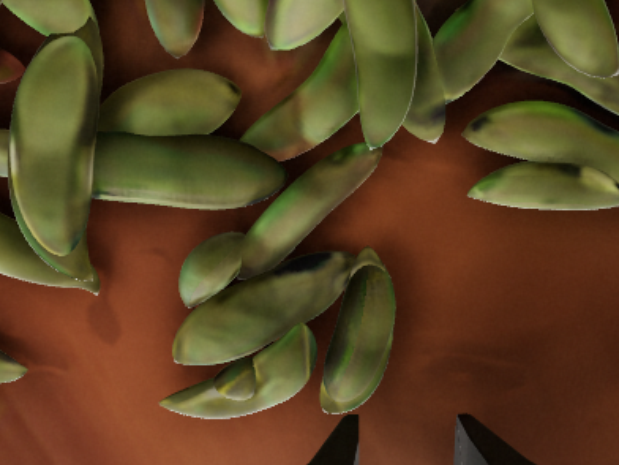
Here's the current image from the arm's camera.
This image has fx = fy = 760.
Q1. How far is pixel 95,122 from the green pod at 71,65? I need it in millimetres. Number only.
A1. 10

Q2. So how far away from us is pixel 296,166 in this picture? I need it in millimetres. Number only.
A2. 147

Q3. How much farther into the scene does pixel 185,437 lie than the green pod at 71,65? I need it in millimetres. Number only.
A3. 40

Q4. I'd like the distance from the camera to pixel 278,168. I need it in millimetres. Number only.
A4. 141

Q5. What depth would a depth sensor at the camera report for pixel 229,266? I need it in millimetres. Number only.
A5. 148

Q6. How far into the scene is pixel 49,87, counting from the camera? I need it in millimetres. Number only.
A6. 131

